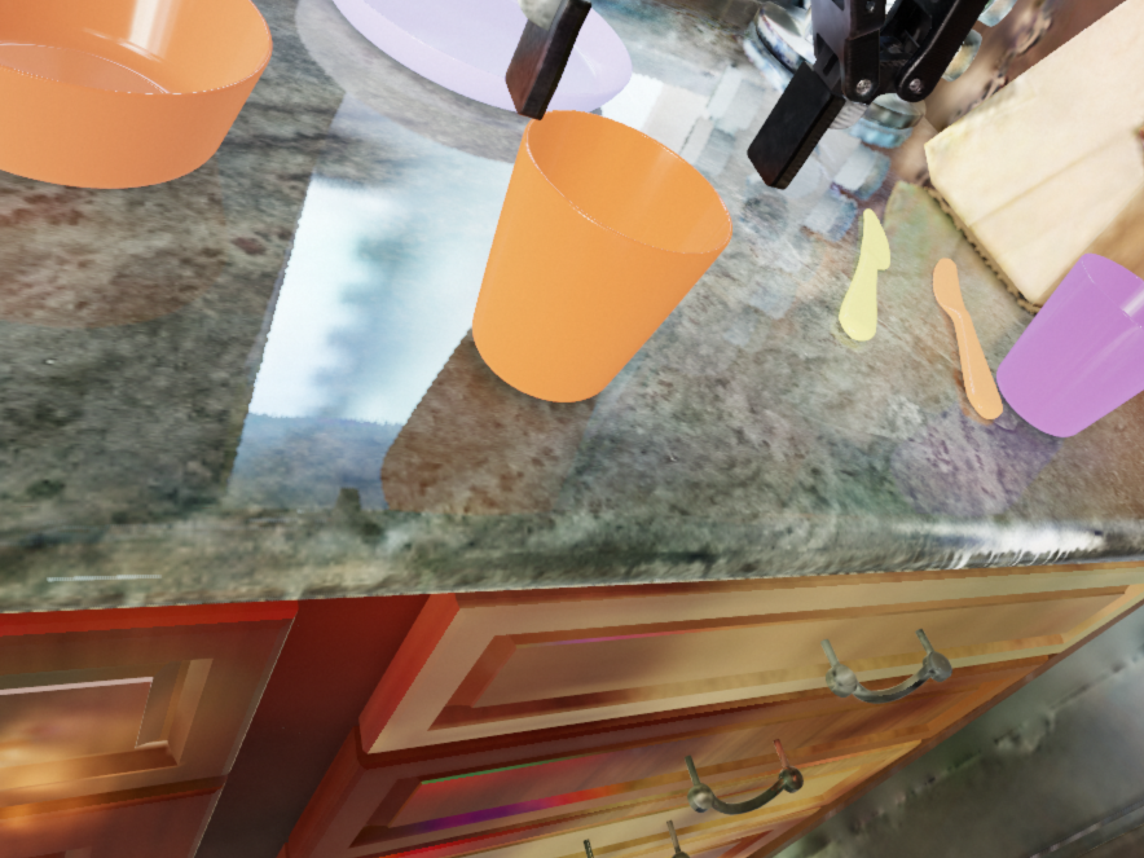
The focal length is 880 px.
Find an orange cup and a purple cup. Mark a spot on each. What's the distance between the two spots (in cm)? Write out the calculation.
Orange cup: at (566, 212), depth ≈ 26.5 cm
Purple cup: at (1086, 373), depth ≈ 46.8 cm
Gap in the image plane ≈ 25.7 cm
Depth gap = 46.8 - 26.5 = 20.3 cm
Distance = √(gap in the image plane² + depth gap²) = √(25.7² + 20.3²) = 32.8 cm
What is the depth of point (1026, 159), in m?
0.65
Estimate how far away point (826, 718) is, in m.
0.64
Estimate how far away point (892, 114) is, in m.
0.77
